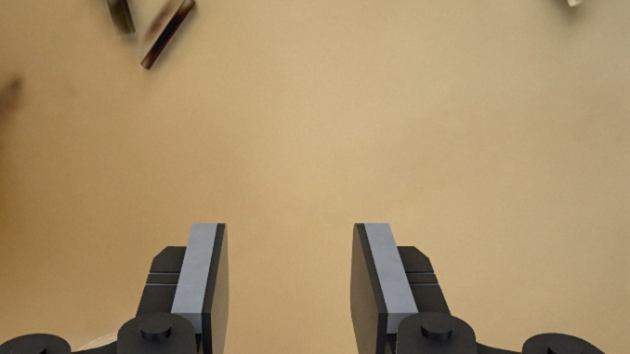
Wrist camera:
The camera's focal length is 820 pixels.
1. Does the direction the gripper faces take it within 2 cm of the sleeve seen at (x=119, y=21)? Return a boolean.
false
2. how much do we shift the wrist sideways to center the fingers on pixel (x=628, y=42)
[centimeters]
Looks like 12.6 cm right.
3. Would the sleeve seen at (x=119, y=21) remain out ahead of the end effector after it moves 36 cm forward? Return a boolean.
false
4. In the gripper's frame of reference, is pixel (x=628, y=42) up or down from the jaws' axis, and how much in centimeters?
0.9 cm up in the wrist view.
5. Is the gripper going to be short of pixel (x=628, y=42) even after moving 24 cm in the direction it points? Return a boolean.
false
